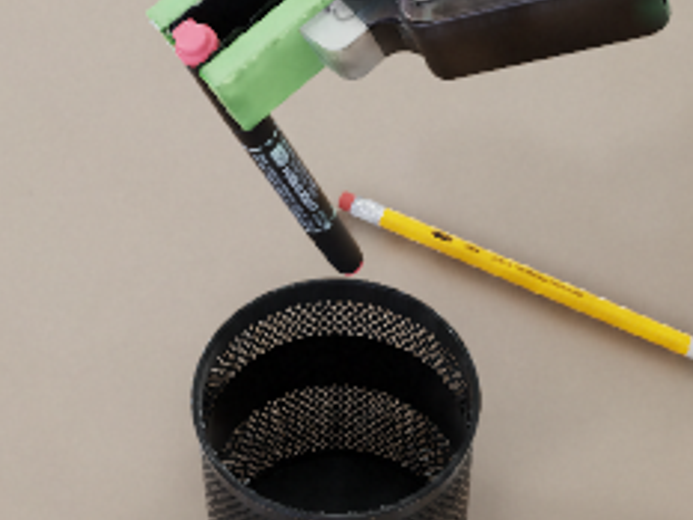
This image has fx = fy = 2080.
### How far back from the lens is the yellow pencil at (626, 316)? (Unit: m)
0.725 metres

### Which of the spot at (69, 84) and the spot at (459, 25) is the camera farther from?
the spot at (69, 84)

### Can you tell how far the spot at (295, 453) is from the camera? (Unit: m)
0.701 metres

